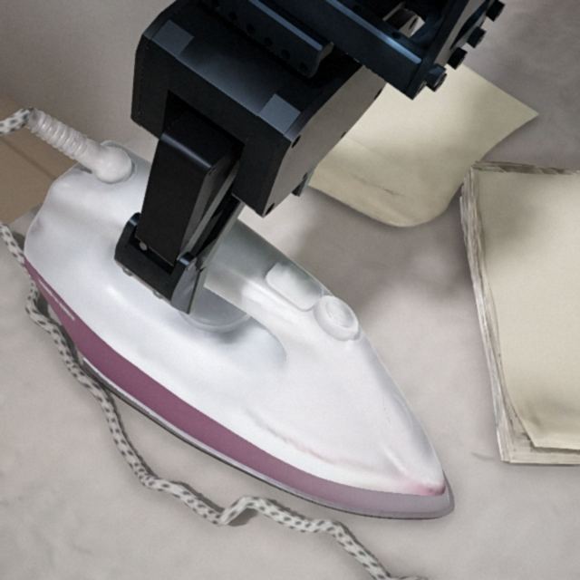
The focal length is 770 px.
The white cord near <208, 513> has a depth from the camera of 35.4 cm.
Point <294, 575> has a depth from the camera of 36.5 cm.
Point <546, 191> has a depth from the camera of 46.4 cm.
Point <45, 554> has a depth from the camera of 36.1 cm.
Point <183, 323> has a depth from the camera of 36.9 cm.
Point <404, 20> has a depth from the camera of 24.2 cm.
